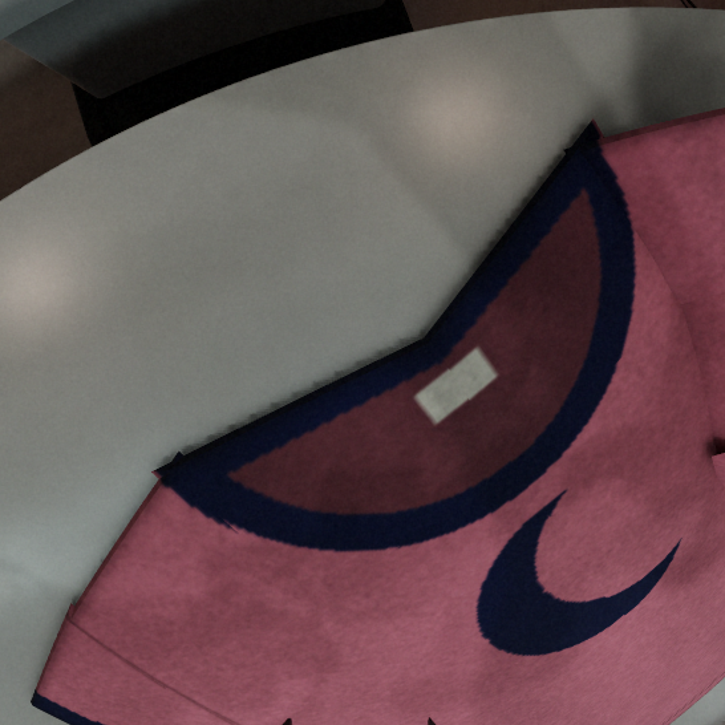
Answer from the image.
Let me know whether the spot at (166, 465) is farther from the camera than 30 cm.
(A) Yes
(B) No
B
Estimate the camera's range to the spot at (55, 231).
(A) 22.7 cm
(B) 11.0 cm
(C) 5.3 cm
B
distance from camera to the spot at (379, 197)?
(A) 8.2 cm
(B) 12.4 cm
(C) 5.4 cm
B
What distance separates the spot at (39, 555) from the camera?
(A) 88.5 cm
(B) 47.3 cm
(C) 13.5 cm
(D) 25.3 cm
C
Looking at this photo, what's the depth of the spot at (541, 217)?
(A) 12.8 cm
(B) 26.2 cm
A
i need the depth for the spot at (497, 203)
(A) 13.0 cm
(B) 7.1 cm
A
